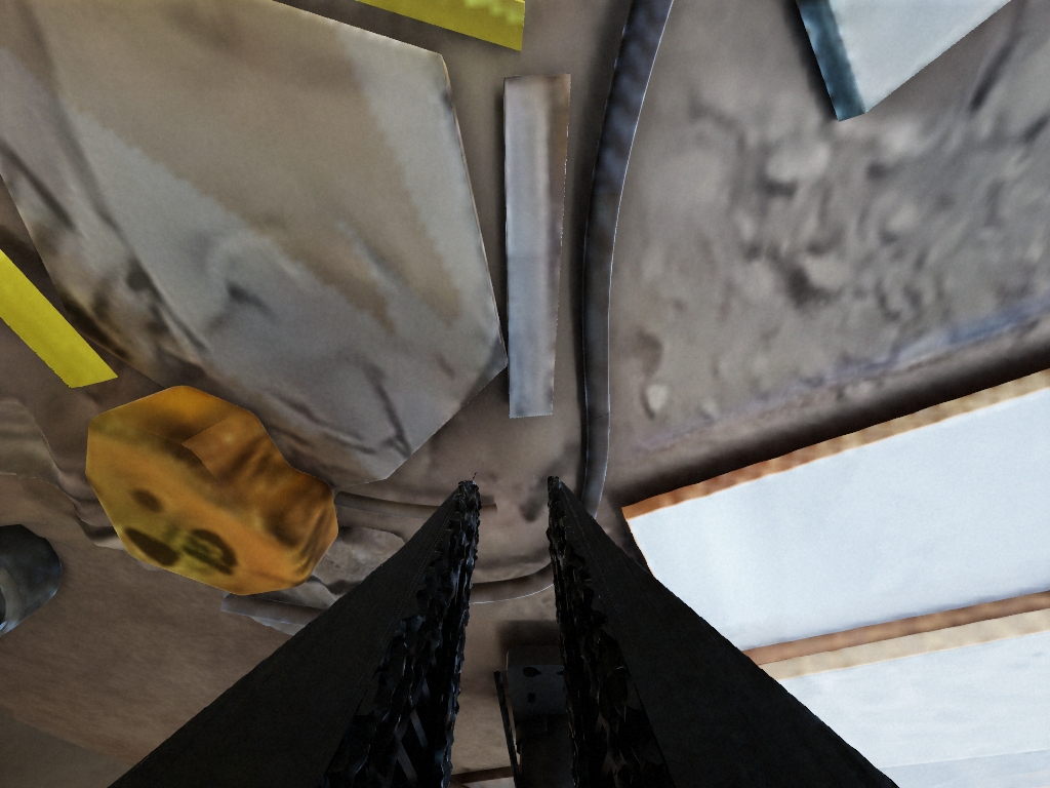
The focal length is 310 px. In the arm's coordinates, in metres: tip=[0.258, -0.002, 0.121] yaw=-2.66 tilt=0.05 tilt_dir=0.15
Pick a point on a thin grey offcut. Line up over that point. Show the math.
Thin grey offcut: pixel (529, 362)
Going straight down, the gripper lands at: (519, 416)
Gap right in the image ≈ 0.005 m
Gap up in the image ≈ 0.029 m
Image right, in the arm's axes = (cos(yaw), sin(yaw)) = (cos(-2.66), sin(-2.66)) = (-0.886, -0.463)
Image up, in the arm's axes = (-sin(yaw), cos(yaw)) = (0.463, -0.886)
Move = gap right · image right + gap up · image up = 0.005 · (-0.886, -0.463) + 0.029 · (0.463, -0.886) = (0.009, -0.028) m
Target = tip + move = (0.258, -0.002) + (0.009, -0.028) = (0.267, -0.030) m
Length of the move = √(0.009² + (-0.028)²) = 0.029 m
Lined up before the move (within 0.02 m)? 0.029 ≥ 0.02, so no
